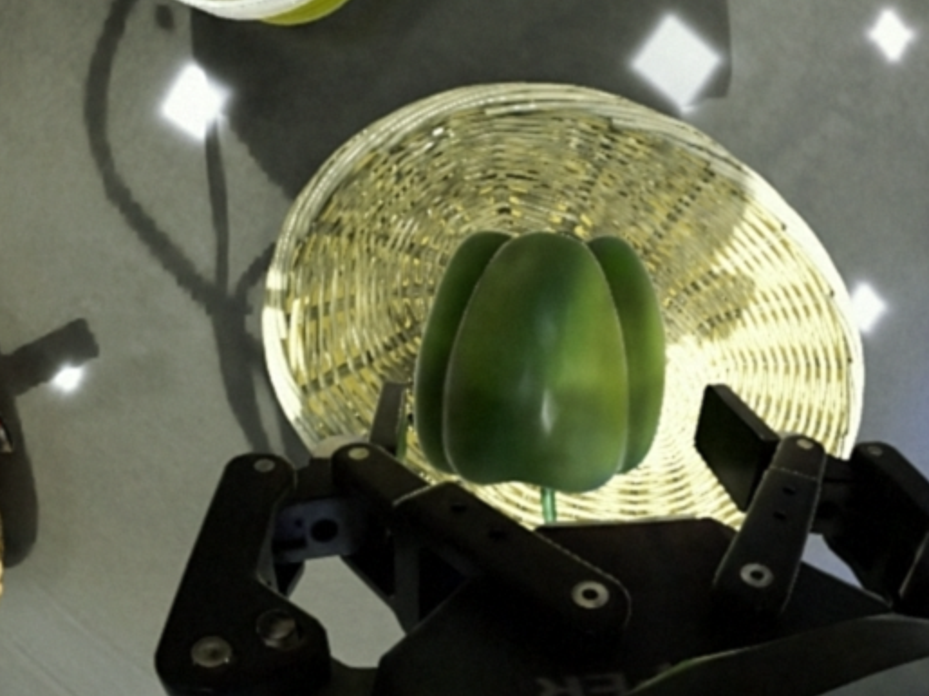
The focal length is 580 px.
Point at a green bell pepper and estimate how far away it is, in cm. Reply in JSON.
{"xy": [570, 317], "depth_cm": 14.9}
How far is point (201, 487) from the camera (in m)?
0.245
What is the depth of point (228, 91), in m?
0.197
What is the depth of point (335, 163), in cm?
15.4
